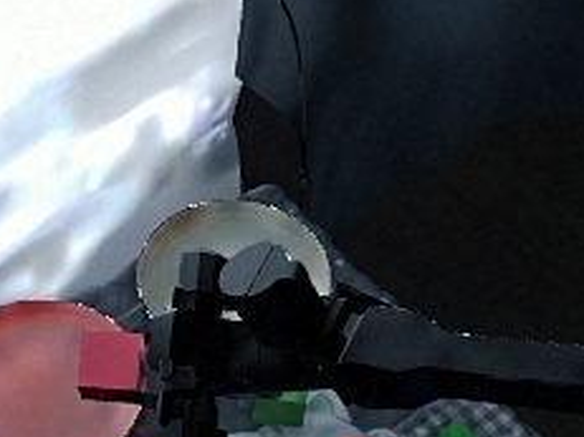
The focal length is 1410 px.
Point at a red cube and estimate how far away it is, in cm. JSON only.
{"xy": [104, 370], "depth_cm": 118.3}
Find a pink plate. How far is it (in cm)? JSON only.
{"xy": [3, 400], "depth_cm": 134.9}
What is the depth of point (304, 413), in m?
1.356
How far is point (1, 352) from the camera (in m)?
1.377
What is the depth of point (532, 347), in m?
1.035
